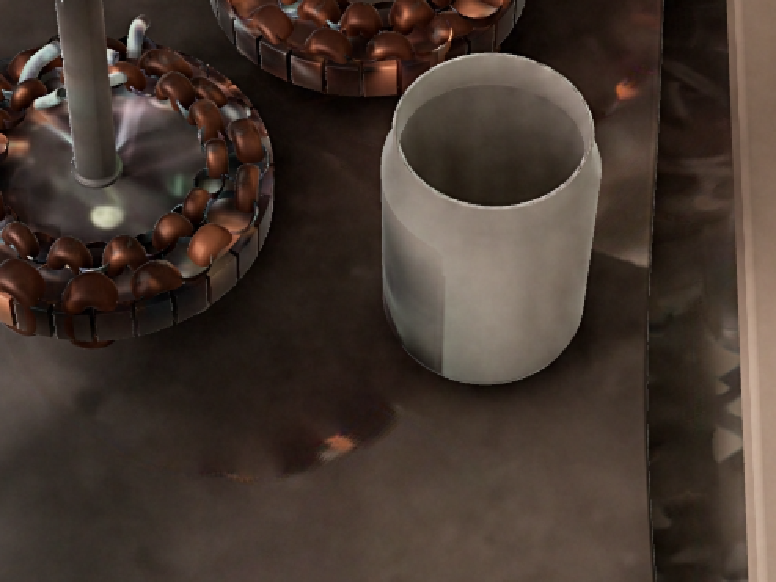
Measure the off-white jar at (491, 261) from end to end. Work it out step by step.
True size ≈ 12.5 cm
Edges: (491, 53), (491, 383)
Size in the image = 383 - 53 = 330 px
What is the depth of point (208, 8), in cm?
85.8
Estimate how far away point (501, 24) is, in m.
0.802
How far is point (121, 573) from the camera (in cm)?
70.1
